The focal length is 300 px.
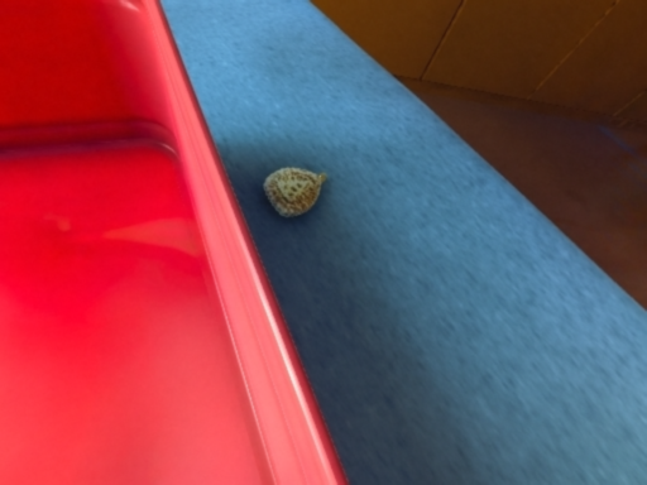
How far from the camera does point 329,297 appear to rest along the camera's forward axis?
0.113m

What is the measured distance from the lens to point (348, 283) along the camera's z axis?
0.387 feet

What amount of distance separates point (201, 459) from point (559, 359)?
0.138 metres

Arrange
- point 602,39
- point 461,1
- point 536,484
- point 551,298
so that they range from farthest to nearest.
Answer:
point 602,39, point 461,1, point 551,298, point 536,484

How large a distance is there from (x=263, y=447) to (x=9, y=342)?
0.245 feet

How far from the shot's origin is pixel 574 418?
4.50 inches

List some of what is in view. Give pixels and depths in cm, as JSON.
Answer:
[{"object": "speckled brown pendant", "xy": [305, 186], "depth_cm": 12.7}]

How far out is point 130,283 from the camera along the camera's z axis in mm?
97

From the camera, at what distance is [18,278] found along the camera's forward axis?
9.0 centimetres

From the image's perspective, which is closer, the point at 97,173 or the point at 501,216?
the point at 97,173

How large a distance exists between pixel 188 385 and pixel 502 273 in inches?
5.31

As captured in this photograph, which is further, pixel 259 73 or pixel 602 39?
pixel 602 39

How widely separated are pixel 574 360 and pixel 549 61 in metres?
1.339

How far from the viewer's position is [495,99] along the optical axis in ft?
3.902

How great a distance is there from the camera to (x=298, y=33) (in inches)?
7.71

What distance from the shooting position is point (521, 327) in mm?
128

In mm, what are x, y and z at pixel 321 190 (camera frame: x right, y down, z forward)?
(-1, -24, 137)

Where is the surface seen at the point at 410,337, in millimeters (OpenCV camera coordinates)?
(32, 36, 113)
